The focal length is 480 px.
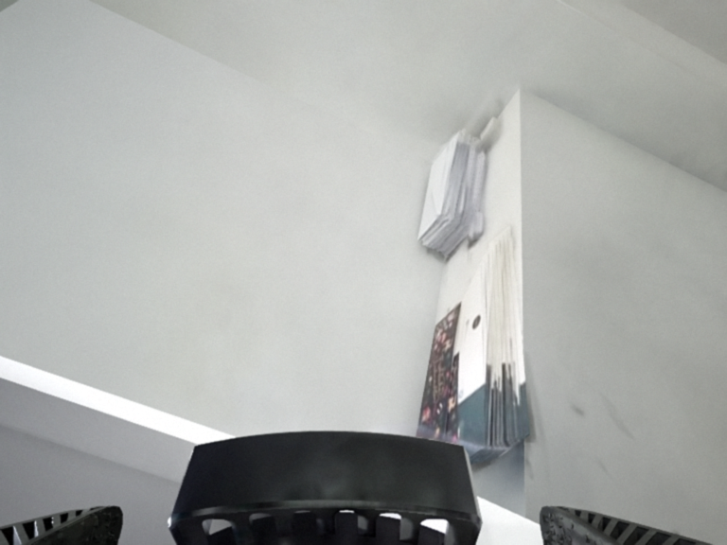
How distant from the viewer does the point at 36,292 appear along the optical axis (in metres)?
0.679

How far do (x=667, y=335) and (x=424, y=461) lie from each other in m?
0.714

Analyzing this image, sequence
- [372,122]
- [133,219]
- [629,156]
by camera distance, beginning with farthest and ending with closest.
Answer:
[372,122], [629,156], [133,219]

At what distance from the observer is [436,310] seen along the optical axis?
932 mm

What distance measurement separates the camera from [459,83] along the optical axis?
1.017 metres

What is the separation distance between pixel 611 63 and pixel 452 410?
2.445 ft

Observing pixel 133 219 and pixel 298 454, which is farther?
pixel 133 219

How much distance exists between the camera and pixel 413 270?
967 millimetres

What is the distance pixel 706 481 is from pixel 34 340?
87.2 centimetres

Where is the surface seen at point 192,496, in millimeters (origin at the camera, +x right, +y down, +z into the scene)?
(-46, 60, 127)

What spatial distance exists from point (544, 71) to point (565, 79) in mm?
45

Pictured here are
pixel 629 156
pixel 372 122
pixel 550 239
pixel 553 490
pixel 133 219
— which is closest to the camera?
pixel 553 490

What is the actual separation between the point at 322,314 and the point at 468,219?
13.01 inches

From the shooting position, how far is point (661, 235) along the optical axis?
2.831 feet

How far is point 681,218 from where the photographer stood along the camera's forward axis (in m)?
0.929

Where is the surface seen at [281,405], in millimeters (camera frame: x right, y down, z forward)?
(-124, 201, 721)

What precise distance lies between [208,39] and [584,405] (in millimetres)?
1029

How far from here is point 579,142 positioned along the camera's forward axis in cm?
95.5

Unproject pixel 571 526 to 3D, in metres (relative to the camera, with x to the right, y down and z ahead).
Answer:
(0.041, 0.050, 0.095)

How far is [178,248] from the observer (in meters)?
0.799

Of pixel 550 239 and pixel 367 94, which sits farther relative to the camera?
pixel 367 94

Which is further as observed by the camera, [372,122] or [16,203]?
[372,122]

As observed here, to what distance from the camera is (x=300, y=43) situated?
3.352ft
